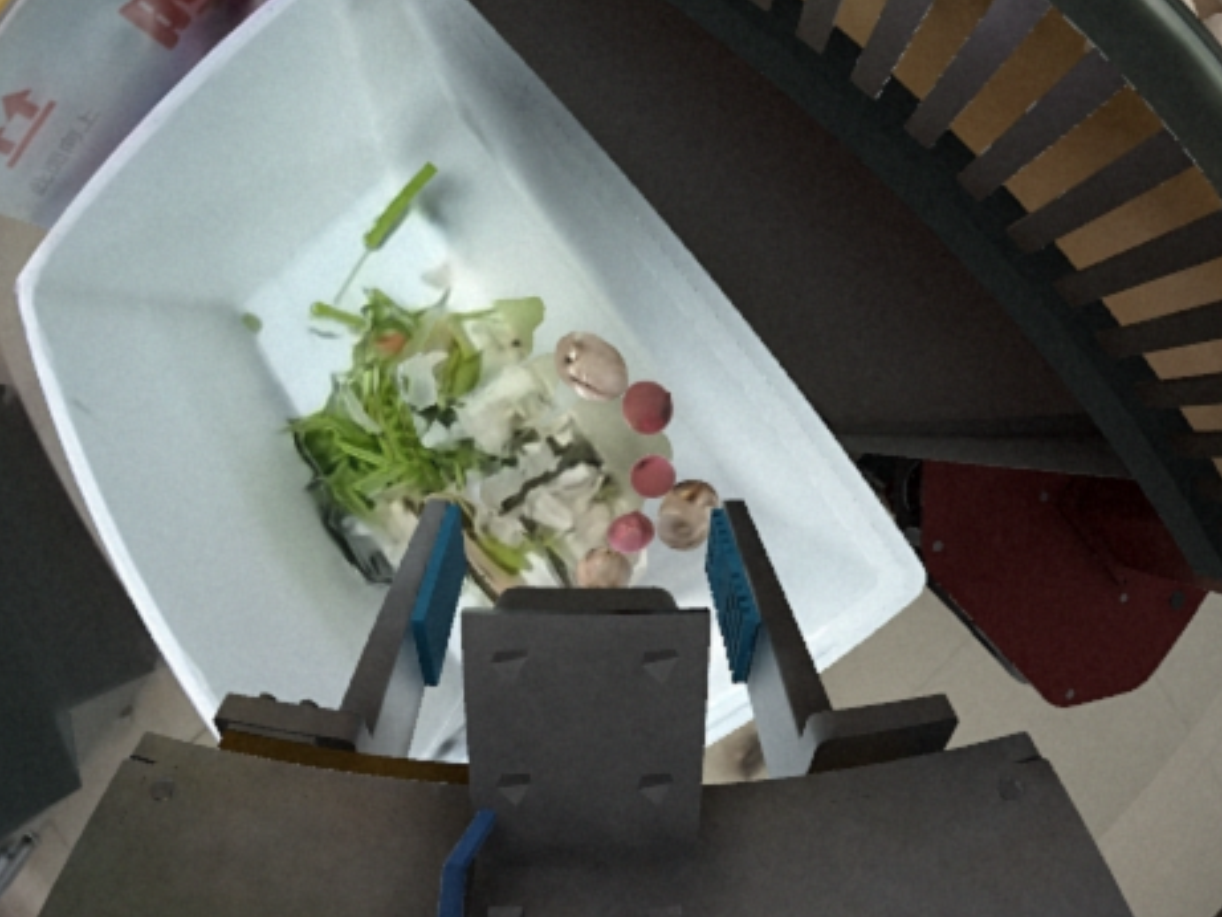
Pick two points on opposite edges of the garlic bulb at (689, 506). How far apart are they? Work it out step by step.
True span ~ 6.6 cm
Edge pixels: (672, 548), (701, 480)
Apparent span = sqrt((701 - 672)**2 + (548 - 480)**2) = 74 px
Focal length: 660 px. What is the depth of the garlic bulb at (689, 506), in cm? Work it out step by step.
Distance = focal length * true span / apparent span = 660 * 6.6 / 74 = 58.9 cm
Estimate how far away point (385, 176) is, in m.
0.683
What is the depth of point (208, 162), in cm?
49.3
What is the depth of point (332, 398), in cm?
67.9
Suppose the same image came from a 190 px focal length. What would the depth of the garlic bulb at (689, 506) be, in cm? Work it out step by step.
Distance = focal length * true span / apparent span = 190 * 6.6 / 74 = 16.9 cm
